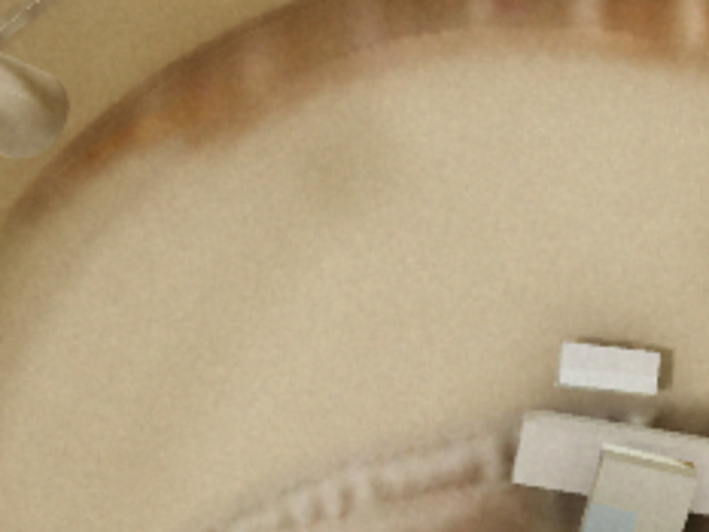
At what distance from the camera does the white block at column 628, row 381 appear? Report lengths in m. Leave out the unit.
0.239

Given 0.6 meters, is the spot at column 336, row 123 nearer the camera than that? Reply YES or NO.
YES

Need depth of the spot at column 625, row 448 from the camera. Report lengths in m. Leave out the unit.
0.246

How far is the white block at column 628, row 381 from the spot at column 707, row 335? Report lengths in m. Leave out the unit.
0.023

